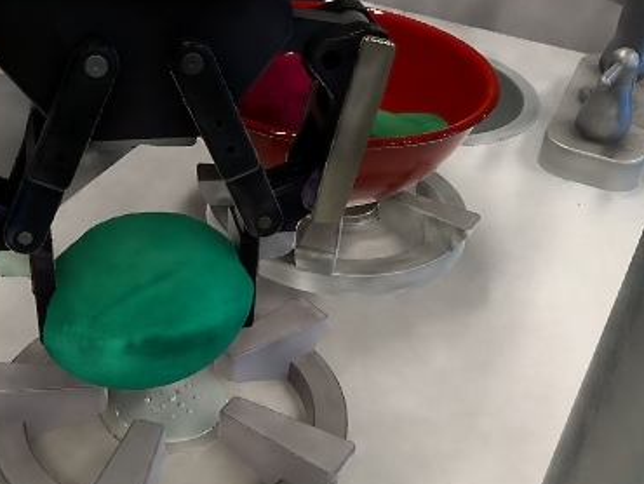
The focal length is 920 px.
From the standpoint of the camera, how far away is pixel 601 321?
423mm

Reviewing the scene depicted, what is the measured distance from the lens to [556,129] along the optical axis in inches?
21.40

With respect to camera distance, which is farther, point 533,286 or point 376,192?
point 533,286

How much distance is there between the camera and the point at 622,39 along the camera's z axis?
55.6cm

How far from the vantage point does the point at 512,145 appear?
1.844 feet

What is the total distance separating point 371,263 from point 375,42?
175 mm

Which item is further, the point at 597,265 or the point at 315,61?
the point at 597,265

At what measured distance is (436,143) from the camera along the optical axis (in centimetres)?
39.6

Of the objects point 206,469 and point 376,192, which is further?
point 376,192

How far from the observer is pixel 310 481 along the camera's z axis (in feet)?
0.98

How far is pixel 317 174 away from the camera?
280 millimetres

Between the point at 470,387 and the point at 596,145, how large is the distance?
8.43 inches

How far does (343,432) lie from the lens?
329 millimetres

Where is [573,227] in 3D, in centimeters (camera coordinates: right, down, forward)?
(13.1, -0.7, 49.0)

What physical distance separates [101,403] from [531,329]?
0.20m

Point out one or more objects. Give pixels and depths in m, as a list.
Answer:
- toy tap knob (608, 126): 0.527 m

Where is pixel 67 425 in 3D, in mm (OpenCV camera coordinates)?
(-92, 66, 322)

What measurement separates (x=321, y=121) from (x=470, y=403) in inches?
5.72
